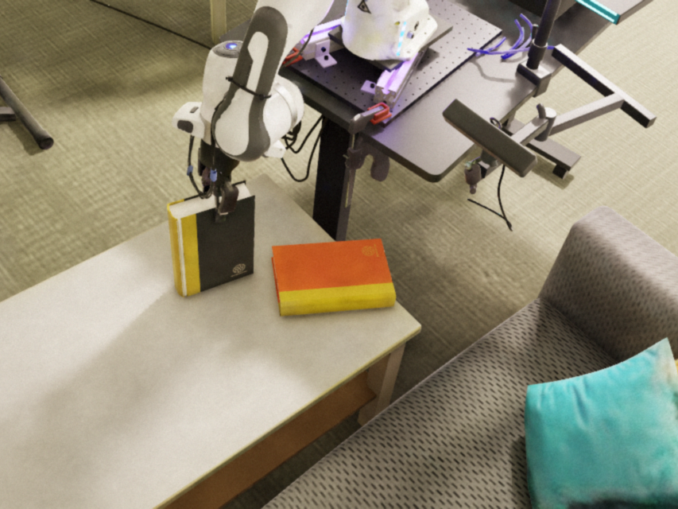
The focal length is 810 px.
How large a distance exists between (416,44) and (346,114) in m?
0.226

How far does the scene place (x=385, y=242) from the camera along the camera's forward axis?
244.4 cm

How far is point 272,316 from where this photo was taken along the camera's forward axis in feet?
5.548

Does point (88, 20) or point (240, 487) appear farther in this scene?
point (88, 20)

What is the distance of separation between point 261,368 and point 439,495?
417 millimetres

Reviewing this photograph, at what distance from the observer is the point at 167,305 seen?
1.685 m

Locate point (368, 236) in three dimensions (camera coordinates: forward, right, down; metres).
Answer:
(2.452, 0.089, -0.054)

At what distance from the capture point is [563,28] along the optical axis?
1939mm

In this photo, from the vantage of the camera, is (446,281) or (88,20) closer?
(446,281)

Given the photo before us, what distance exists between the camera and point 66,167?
2.519 m

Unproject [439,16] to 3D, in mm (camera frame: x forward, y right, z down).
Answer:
(1900, 237, -558)

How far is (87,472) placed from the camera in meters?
1.443

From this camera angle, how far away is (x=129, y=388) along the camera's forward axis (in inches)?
61.22

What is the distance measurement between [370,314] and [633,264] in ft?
1.789

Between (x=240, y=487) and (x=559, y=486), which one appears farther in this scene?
(x=240, y=487)

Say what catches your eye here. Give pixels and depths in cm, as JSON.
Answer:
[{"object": "book", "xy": [192, 221], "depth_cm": 153.7}]

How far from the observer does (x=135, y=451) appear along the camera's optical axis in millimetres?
1475

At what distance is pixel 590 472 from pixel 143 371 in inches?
33.33
